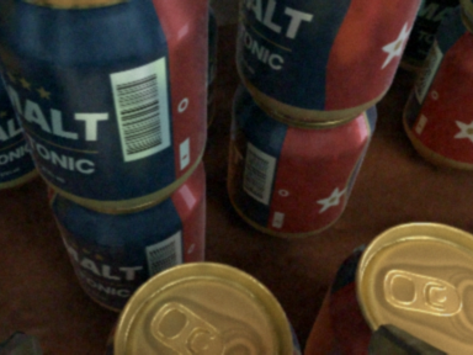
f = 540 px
If the hand keeps moving straight where it points, how far until the fingertips are level with the red blue can located at (308, 184)? Answer in a sentence. Answer: Looking down the gripper's axis, the fingertips are behind the red blue can located at (308, 184) by 102 mm.
Teleop check — nudging the hand 40 mm forward, would it still be short of the spot at (308, 48)? Answer: yes
how far ahead along the gripper direction is the spot at (129, 200)
Answer in a sentence. Answer: The spot at (129, 200) lies ahead of the gripper tips, along the gripper axis, by 54 mm.
